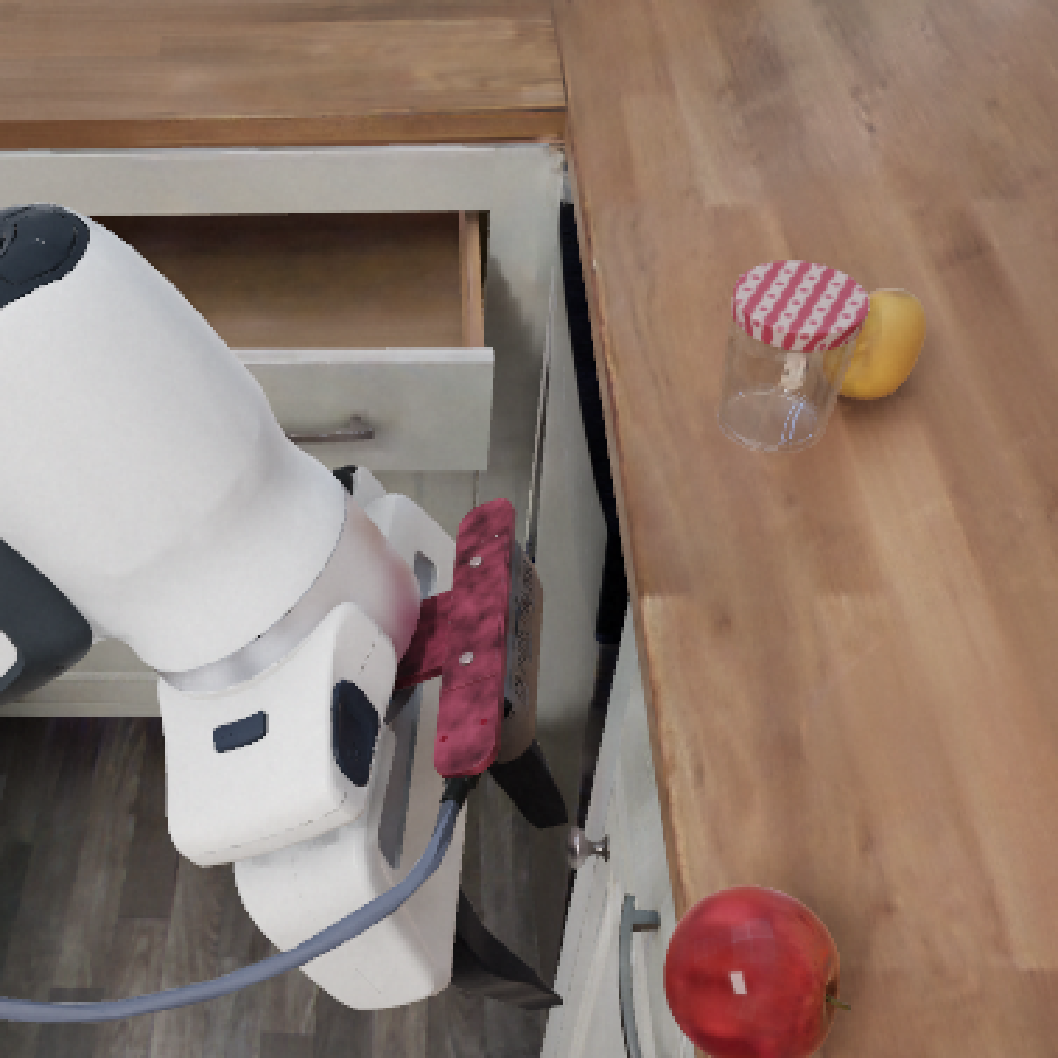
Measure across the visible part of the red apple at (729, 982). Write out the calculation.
Actual size ≈ 7.4 cm
Edge pixels: (666, 997), (839, 959)
Size in pixels = sqrt((839 - 666)^2 + (997 - 959)^2) = 177 px
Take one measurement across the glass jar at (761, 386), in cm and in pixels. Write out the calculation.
Actual size ≈ 7.5 cm
Edge pixels: (719, 379), (836, 401)
Size in pixels = sqrt((836 - 719)^2 + (401 - 379)^2) = 119 px
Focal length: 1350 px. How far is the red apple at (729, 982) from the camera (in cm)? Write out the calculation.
Distance from the camera = focal length * actual size / size in pixels = 1350 * 7.4 / 177 = 56.4 cm
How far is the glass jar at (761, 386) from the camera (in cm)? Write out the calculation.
Distance from the camera = focal length * actual size / size in pixels = 1350 * 7.5 / 119 = 85.1 cm
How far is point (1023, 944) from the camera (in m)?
0.649
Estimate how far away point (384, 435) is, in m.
1.196
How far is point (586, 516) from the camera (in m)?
1.024
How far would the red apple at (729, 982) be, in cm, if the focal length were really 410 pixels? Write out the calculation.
Distance from the camera = focal length * actual size / size in pixels = 410 * 7.4 / 177 = 17.1 cm
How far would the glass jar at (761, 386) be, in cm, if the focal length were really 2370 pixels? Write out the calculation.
Distance from the camera = focal length * actual size / size in pixels = 2370 * 7.5 / 119 = 149.4 cm
